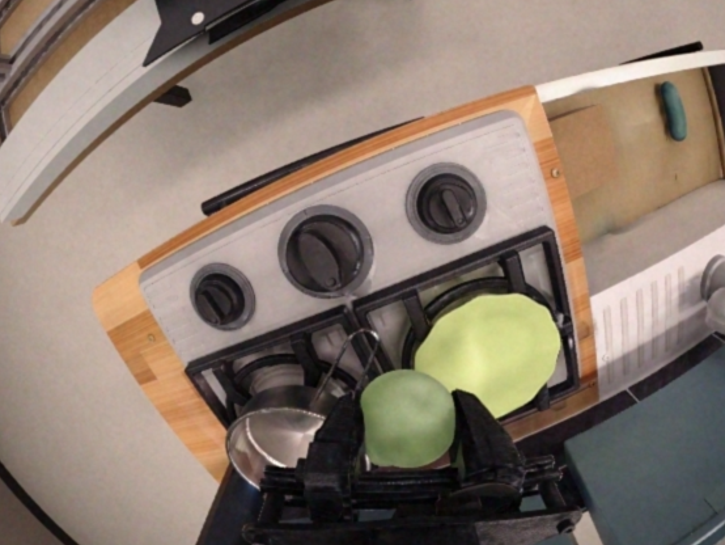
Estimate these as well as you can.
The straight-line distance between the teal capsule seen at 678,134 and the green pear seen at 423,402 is 39.4 centimeters.
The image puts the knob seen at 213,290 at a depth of 20.8 centimeters.
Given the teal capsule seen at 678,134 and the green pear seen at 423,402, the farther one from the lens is the teal capsule.
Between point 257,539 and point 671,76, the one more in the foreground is point 257,539.
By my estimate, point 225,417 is 25.0 centimeters from the camera.
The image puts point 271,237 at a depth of 21.2 centimeters.
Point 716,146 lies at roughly 26.0 centimeters from the camera.
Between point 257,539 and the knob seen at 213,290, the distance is 16.0 centimeters.
